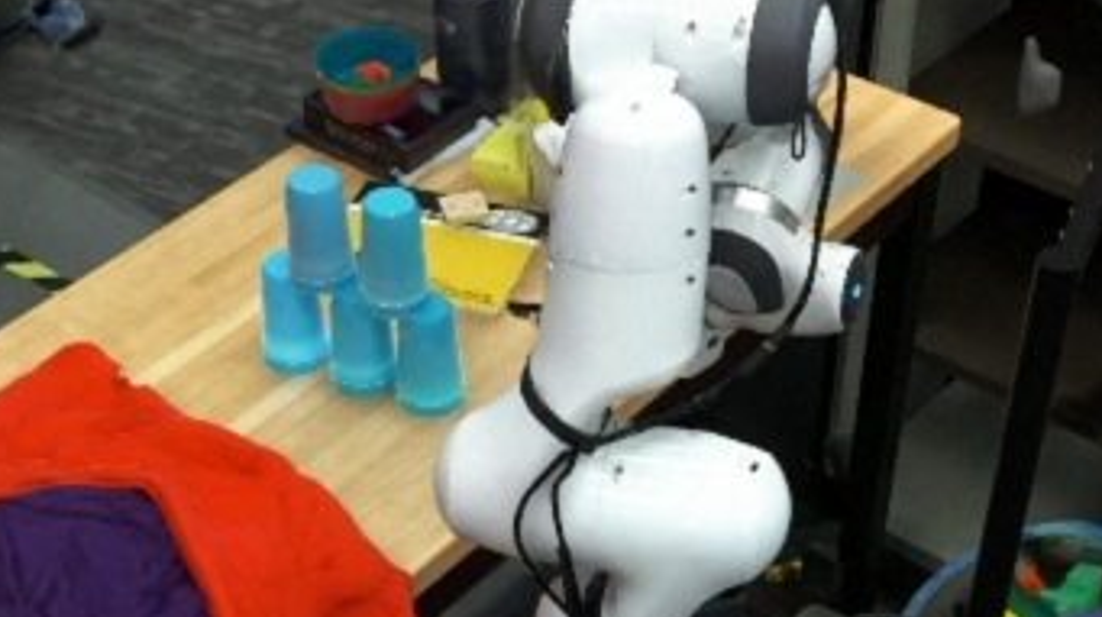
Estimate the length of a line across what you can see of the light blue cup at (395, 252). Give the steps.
Real span: about 13.1 cm
Edge pixels: (395, 187), (395, 319)
Apparent span = 319 - 187 = 132 px
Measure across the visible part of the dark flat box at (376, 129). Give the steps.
Real span: about 18.6 cm
Edge pixels: (320, 135), (474, 120)
Apparent span = sqrt((474 - 320)^2 + (135 - 120)^2) = 155 px
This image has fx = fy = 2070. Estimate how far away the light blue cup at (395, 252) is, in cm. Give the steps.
Depth = focal length * real span / apparent span = 2070 * 13.1 / 132 = 205.4 cm
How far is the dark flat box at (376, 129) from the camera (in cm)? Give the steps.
Depth = focal length * real span / apparent span = 2070 * 18.6 / 155 = 248.4 cm
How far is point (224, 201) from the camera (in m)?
2.409
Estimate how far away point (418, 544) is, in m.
1.974
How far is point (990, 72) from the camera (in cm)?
301.3
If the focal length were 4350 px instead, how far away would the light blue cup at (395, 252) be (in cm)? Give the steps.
Depth = focal length * real span / apparent span = 4350 * 13.1 / 132 = 431.7 cm
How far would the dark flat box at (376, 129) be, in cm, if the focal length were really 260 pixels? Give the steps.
Depth = focal length * real span / apparent span = 260 * 18.6 / 155 = 31.2 cm
